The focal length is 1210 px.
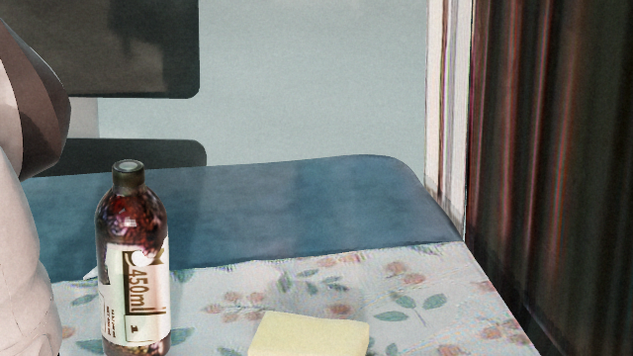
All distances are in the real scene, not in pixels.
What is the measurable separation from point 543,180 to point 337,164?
0.265 metres

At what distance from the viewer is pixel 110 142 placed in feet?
7.151

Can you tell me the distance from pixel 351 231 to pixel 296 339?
0.904ft

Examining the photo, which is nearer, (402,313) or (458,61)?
(402,313)

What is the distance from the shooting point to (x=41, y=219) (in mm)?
1368

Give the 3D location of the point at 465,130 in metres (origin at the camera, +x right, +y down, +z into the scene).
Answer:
(0.187, -0.060, 1.520)

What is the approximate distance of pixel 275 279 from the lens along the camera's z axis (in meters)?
1.252

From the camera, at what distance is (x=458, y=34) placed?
4.804 feet

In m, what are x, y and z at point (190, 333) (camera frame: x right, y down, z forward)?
(-0.121, 0.150, 1.161)

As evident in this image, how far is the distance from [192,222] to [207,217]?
0.022 meters

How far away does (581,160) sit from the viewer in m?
1.329

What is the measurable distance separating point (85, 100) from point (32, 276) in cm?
151.5

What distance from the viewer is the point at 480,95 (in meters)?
1.485

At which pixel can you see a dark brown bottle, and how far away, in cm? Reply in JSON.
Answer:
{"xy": [124, 266], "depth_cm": 105.7}

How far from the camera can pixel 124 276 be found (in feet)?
3.482

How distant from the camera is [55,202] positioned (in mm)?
1407

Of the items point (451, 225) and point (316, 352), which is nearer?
point (316, 352)

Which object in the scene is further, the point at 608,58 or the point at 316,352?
the point at 608,58
